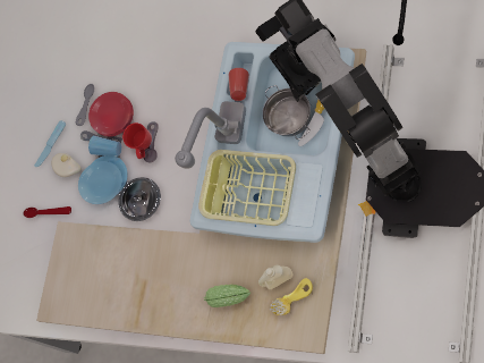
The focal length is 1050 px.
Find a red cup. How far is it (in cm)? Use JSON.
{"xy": [237, 77], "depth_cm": 209.8}
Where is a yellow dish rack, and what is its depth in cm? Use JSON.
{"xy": [213, 209], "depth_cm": 206.7}
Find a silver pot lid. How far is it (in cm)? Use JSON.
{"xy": [139, 200], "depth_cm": 221.5}
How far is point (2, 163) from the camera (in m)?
2.343
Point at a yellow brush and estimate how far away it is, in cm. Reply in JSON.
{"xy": [279, 309], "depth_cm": 204.5}
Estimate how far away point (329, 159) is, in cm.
202.7
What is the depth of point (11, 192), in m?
2.317
